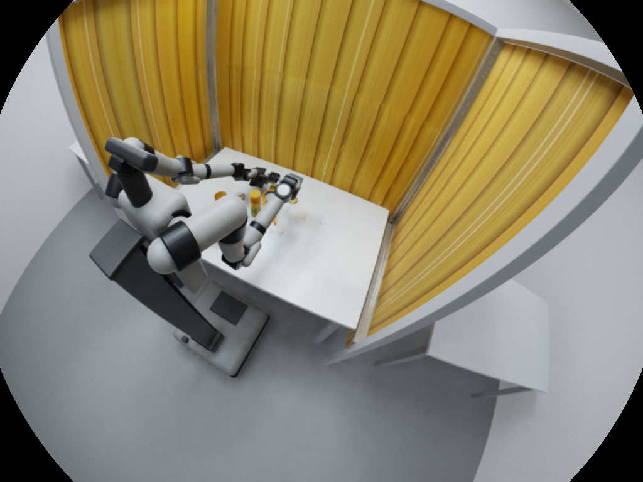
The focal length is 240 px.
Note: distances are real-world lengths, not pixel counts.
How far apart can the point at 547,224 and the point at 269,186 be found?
1215mm

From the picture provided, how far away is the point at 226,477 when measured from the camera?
884mm

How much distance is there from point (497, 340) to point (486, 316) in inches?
6.14

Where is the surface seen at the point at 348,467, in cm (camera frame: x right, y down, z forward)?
(18.1, 150.2, 106.1)

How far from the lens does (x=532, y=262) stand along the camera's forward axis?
9.86 inches

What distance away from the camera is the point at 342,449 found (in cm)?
114.1

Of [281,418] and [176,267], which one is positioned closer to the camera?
[176,267]

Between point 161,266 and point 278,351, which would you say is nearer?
point 161,266

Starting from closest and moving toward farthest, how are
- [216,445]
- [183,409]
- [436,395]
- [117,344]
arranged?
1. [216,445]
2. [183,409]
3. [117,344]
4. [436,395]

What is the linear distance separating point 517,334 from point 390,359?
32.40 inches

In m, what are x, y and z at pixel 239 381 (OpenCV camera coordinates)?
(-0.530, 0.911, 1.292)

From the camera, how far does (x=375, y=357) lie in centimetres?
155.1

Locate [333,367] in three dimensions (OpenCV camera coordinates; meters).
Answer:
(0.083, 0.862, 1.467)

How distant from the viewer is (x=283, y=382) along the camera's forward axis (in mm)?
1351

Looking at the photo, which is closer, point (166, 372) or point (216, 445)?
point (216, 445)

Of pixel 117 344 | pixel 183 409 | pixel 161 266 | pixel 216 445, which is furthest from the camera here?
pixel 117 344

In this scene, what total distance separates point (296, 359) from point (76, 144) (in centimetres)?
263.8

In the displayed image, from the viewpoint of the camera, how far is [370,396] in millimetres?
1380

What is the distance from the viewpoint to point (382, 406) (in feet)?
4.427

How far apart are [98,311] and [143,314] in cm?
46.6

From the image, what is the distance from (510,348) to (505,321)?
6.75 inches

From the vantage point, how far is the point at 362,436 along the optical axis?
3.962 ft

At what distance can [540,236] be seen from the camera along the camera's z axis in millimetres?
221
